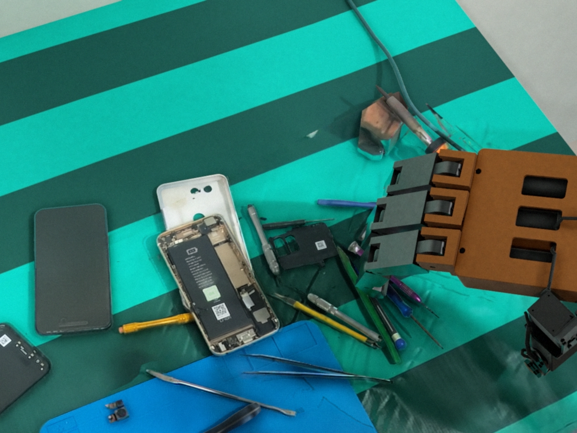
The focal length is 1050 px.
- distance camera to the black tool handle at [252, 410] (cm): 97
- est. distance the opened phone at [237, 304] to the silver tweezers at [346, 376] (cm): 13
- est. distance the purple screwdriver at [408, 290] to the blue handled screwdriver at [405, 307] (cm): 2
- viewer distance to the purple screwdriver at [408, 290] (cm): 105
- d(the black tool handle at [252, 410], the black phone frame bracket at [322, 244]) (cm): 21
